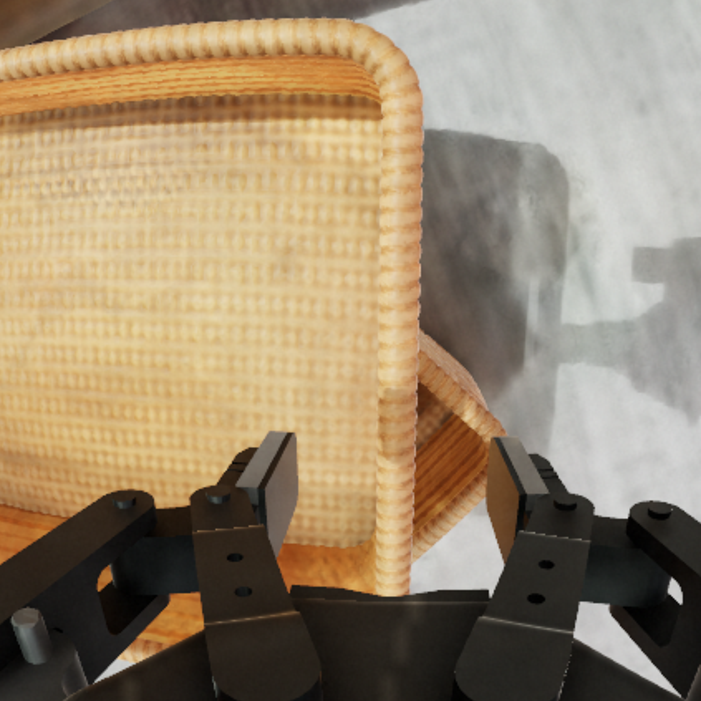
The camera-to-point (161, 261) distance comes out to thirteen inches.
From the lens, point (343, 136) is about twelve inches away.
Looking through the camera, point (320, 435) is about thirteen inches away.
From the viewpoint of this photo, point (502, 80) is sixteen inches away.
